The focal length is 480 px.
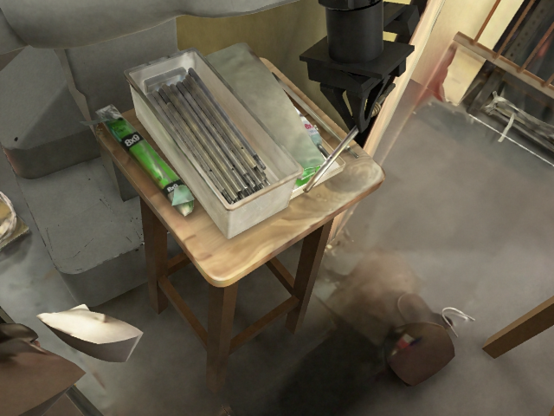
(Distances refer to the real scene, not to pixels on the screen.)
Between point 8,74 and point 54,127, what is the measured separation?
181mm

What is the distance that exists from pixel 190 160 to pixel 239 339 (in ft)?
1.806

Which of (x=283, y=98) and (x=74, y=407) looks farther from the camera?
(x=283, y=98)

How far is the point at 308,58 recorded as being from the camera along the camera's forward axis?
512 millimetres

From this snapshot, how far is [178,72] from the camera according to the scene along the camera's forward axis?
684mm

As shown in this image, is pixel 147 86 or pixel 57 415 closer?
pixel 57 415

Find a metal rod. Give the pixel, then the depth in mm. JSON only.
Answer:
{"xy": [231, 201], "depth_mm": 609}

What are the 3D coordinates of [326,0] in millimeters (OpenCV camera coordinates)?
(46, -193, 444)

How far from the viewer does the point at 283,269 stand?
3.651 ft

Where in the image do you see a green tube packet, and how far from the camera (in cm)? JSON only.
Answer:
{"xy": [170, 184], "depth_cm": 62.1}

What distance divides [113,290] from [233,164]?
25.94 inches

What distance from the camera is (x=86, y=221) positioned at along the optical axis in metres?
1.074

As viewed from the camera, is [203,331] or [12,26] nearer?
[12,26]

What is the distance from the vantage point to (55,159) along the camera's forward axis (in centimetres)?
110.5

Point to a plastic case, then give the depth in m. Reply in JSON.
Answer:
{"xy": [280, 166], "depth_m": 0.624}

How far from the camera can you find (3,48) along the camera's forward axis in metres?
0.460

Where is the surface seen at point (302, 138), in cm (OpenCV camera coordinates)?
(3.6, -9.7, 66.9)

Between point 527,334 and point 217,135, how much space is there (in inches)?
36.42

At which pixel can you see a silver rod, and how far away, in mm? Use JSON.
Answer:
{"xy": [309, 184], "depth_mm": 528}

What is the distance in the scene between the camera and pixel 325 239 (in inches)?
34.40

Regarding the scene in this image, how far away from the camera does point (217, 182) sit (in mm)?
617
